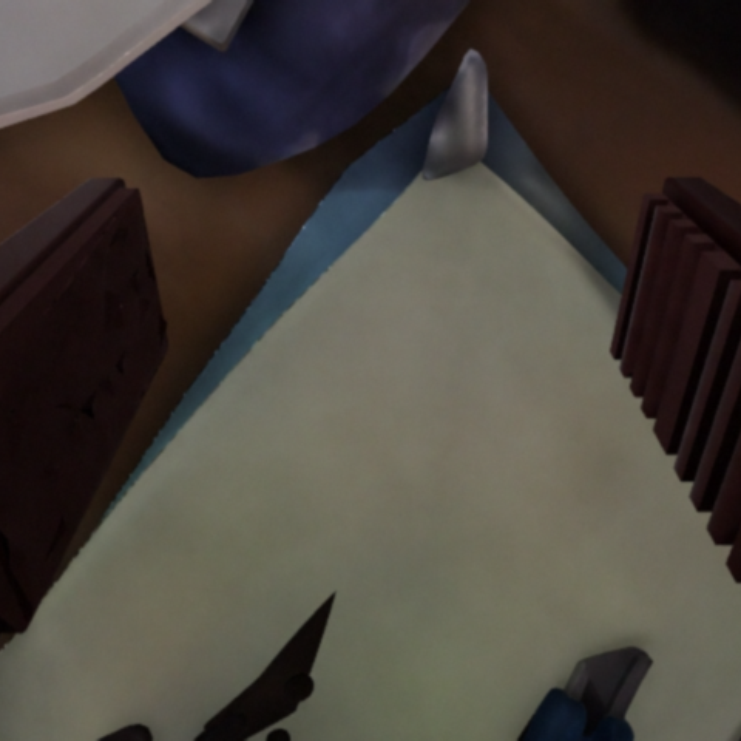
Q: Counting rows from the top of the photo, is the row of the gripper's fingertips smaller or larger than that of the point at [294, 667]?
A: Smaller.
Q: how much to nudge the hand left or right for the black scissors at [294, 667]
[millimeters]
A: Left 22mm.
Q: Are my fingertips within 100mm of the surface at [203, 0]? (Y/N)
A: Y.
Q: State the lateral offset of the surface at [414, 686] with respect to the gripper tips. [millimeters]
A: Right 10mm.
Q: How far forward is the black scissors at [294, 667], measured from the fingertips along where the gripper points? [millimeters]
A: 32mm.
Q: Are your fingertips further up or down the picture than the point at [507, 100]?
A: Down.
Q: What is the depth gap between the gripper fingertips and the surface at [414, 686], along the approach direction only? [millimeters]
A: 37mm.
